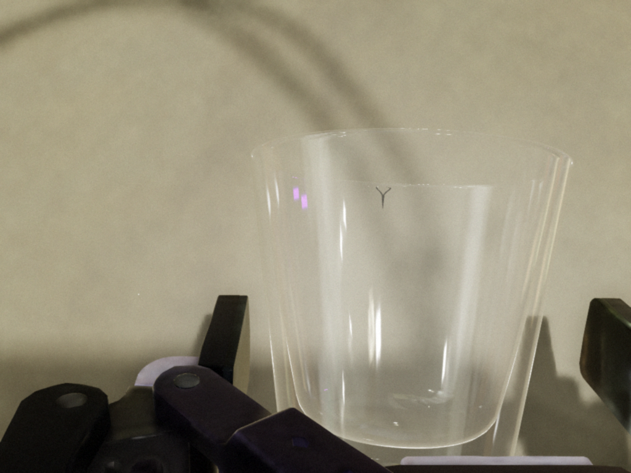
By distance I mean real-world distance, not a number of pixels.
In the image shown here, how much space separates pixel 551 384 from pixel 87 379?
132mm

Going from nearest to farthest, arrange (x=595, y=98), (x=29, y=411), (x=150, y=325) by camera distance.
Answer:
(x=29, y=411), (x=150, y=325), (x=595, y=98)

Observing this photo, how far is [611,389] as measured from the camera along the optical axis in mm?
146

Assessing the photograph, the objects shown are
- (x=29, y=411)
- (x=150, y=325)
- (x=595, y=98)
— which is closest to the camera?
(x=29, y=411)

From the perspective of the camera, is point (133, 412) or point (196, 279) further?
point (196, 279)

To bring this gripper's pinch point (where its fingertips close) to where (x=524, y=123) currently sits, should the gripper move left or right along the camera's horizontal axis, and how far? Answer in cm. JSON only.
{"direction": "right", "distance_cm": 4.1}

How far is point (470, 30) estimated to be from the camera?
0.672ft

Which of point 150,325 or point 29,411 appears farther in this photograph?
point 150,325

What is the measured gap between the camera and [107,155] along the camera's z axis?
0.625 ft

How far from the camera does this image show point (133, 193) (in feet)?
0.618

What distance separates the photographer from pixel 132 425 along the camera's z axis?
0.107 meters

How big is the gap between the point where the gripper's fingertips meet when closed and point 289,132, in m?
0.066

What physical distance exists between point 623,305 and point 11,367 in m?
0.162

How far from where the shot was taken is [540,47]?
0.205m

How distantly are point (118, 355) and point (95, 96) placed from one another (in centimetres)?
7.9

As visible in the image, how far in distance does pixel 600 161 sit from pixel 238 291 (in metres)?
0.119

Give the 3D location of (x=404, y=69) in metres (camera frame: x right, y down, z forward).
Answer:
(0.028, -0.053, 0.201)

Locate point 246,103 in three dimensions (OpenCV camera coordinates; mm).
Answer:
(-21, -41, 196)

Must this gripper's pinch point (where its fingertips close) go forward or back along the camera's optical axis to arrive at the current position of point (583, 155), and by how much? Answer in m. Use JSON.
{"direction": "forward", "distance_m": 0.027}

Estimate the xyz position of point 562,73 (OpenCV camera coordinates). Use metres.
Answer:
(0.079, -0.052, 0.203)

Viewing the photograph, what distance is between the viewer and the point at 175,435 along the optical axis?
0.106 meters

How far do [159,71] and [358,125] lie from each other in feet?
0.210

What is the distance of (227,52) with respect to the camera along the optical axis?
199 mm

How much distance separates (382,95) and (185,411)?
12.8cm

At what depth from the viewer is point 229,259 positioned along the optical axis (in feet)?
0.609

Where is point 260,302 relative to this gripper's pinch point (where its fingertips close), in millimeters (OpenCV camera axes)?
(-41, -1, 12)
